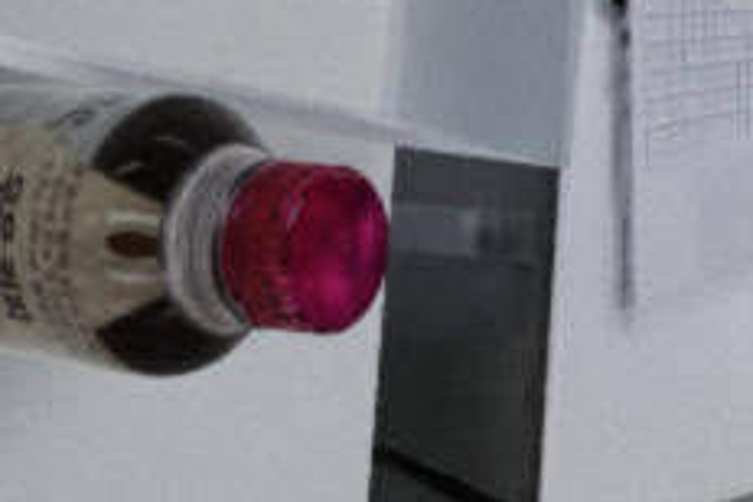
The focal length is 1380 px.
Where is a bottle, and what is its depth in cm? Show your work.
Position in the image: (1, 242)
Edge pixels: (40, 358), (71, 88)
Size in pixels = √((71 - 40)² + (358 - 88)²) = 272 px
Physical size ≈ 6.2 cm
Depth = focal length · physical size / size in pixels = 1380 · 6.2 / 272 = 31.5 cm
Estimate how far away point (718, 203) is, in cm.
100.5
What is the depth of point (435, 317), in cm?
189.1
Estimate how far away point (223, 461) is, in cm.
45.5
